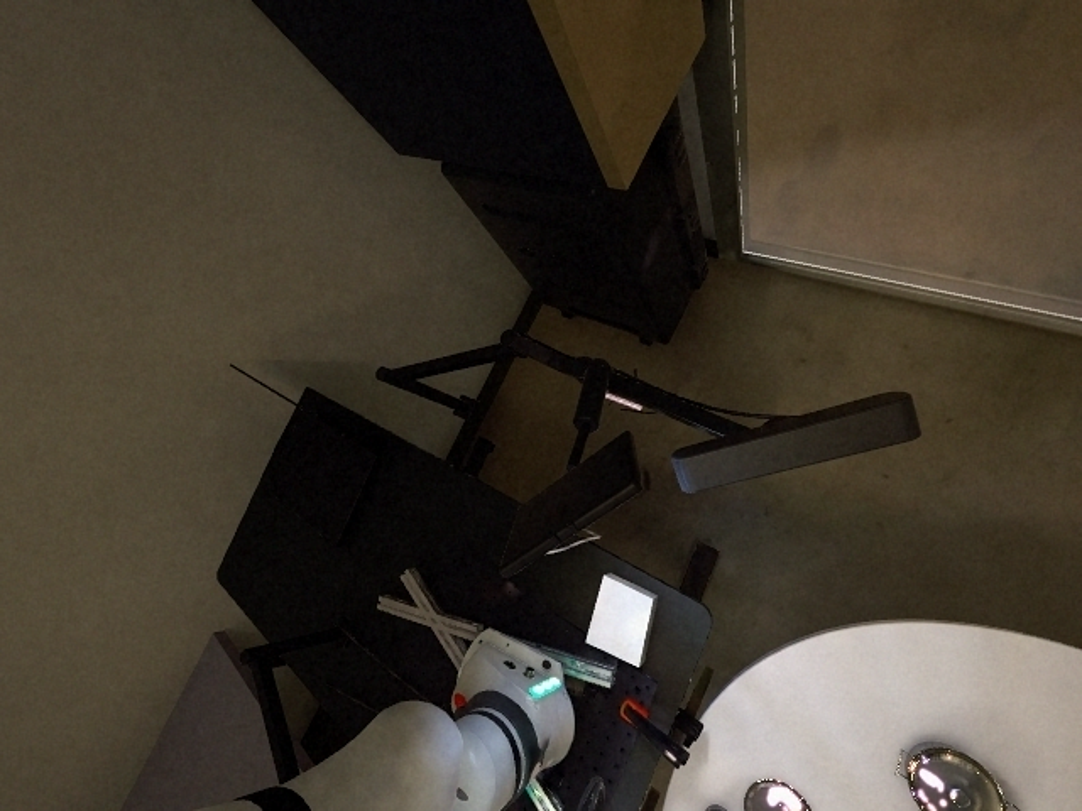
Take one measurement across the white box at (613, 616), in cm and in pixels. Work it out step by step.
Actual size ≈ 9.2 cm
Opposite edges: (593, 611), (650, 627)
Size in the image = √((650 − 593)² + (627 − 611)²) = 59 px
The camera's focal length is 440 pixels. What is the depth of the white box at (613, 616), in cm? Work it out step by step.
Depth = focal length × actual size / size in the image = 440 × 9.2 / 59 = 68.6 cm
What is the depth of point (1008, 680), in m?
0.605
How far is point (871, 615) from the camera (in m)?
1.245
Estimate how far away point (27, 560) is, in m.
0.923
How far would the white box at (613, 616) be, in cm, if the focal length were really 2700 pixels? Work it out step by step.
Depth = focal length × actual size / size in the image = 2700 × 9.2 / 59 = 421.0 cm
